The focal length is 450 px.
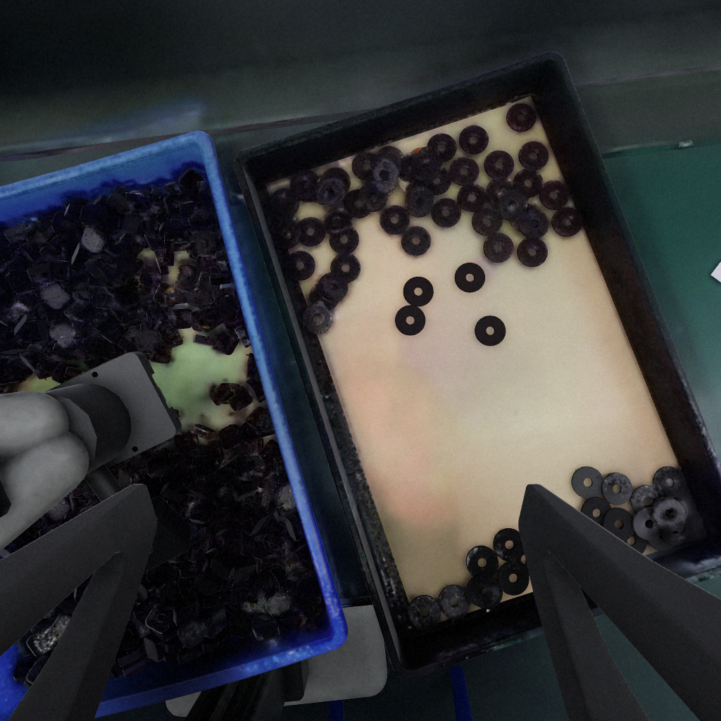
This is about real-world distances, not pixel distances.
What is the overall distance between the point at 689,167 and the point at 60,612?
73.4 cm

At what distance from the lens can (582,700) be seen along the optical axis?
0.265 feet

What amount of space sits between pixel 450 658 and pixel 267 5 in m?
0.656

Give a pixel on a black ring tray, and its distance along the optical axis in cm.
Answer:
(576, 338), 42.7 cm

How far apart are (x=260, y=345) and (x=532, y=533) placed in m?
0.317

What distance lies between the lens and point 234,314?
0.409 metres

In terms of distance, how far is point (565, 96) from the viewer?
1.350 feet

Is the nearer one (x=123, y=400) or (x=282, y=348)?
(x=123, y=400)

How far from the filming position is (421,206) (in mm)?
435

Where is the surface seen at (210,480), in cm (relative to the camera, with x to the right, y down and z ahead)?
(-13.5, 10.8, 40.3)

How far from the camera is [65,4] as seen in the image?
0.483m

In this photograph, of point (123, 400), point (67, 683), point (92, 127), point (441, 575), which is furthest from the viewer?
point (92, 127)

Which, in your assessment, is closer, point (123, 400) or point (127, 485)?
point (123, 400)

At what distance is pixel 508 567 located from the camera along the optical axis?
40.6 centimetres

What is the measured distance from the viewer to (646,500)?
413mm

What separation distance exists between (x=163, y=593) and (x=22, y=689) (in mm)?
164

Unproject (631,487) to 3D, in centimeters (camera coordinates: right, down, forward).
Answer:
(24.9, 11.7, 41.1)

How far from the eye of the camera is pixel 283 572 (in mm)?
414
